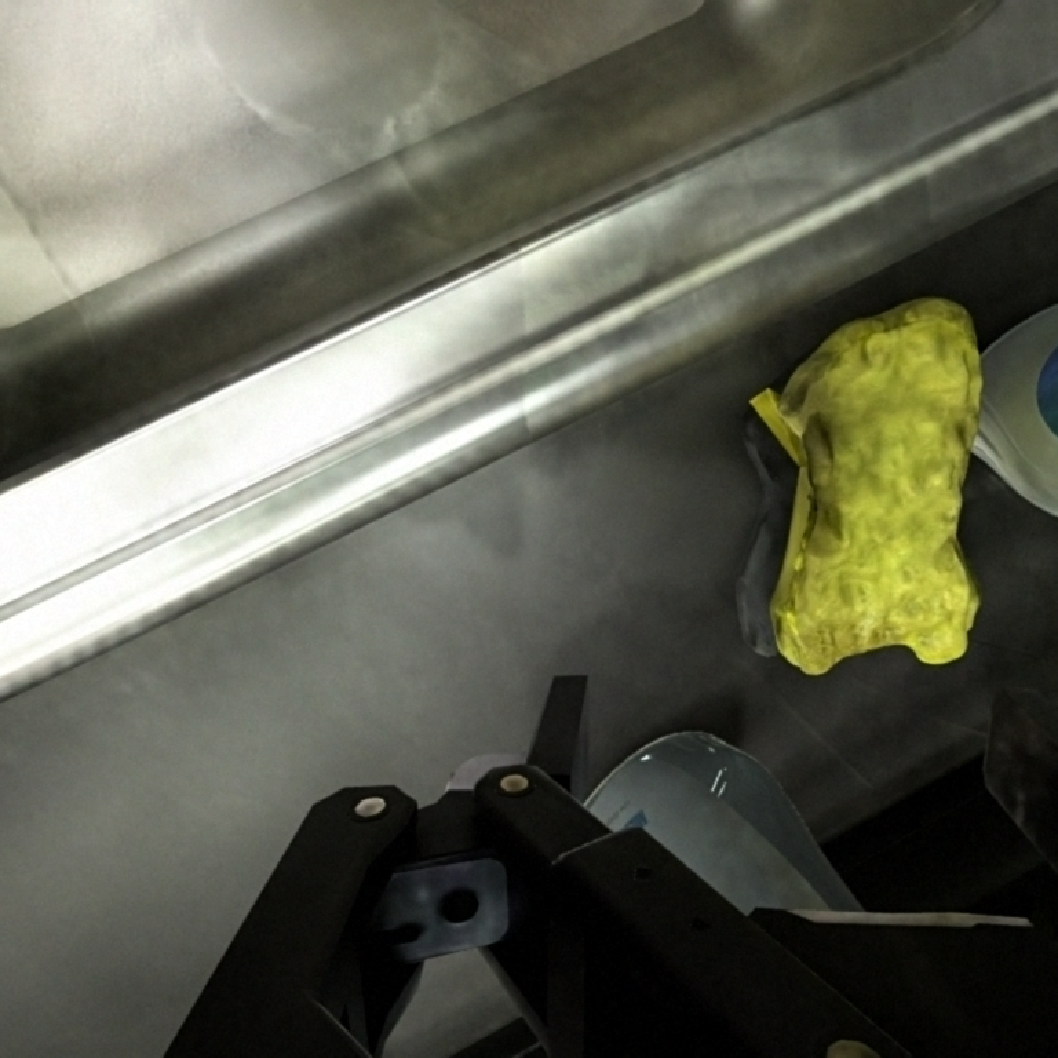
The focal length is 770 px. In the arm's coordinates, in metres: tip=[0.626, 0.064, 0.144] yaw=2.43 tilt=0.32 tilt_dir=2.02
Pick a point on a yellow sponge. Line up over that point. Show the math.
Yellow sponge: pixel (816, 551)
Where the gripper would land: (672, 574)
Offset right in the image ≈ 0.033 m
Offset up in the image ≈ 0.012 m
Image right, in the arm's axes = (cos(yaw), sin(yaw)) = (cos(2.43), sin(2.43)) = (-0.757, 0.653)
Image up, in the arm's axes = (-sin(yaw), cos(yaw)) = (-0.653, -0.757)
Move = offset right · image right + offset up · image up = 0.033 · (-0.757, 0.653) + 0.012 · (-0.653, -0.757) = (-0.033, 0.012) m
New position = tip + move = (0.626, 0.064) + (-0.033, 0.012) = (0.593, 0.076) m
Distance to move = √((-0.033)² + 0.012²) = 0.035 m
Already lined up (within 0.02 m)? 0.035 ≥ 0.02, so no
